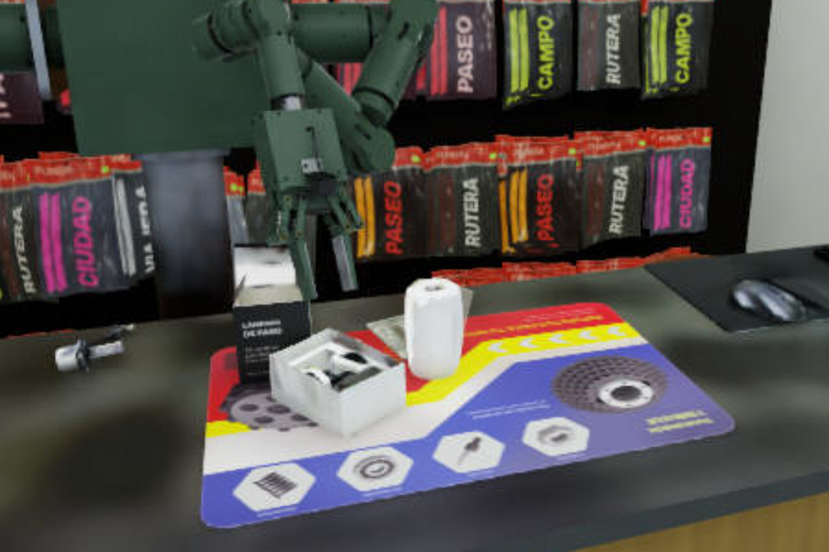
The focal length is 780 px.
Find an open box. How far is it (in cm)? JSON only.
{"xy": [340, 412], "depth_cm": 87.2}
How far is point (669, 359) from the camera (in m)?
1.079
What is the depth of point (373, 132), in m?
1.181
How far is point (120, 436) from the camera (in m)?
0.887
